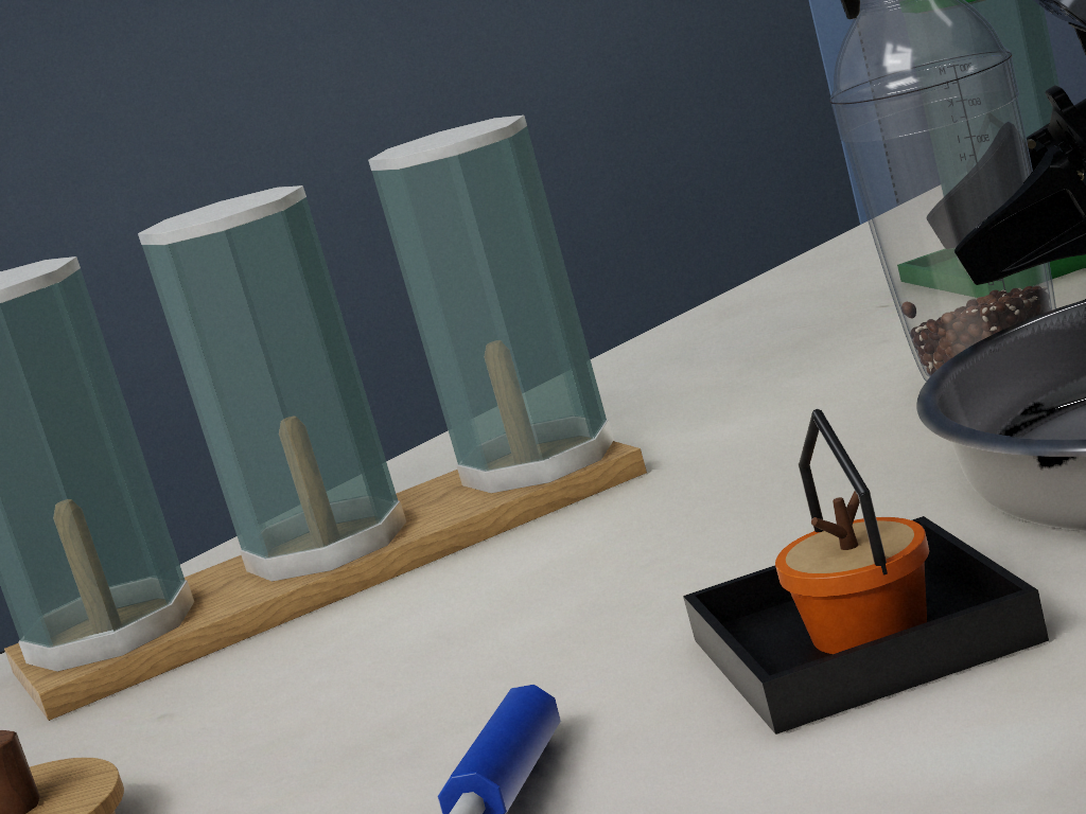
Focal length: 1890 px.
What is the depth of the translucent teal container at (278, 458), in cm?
91.8
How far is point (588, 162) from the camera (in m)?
1.745
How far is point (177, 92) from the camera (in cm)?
150.5
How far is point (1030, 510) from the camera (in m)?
0.767
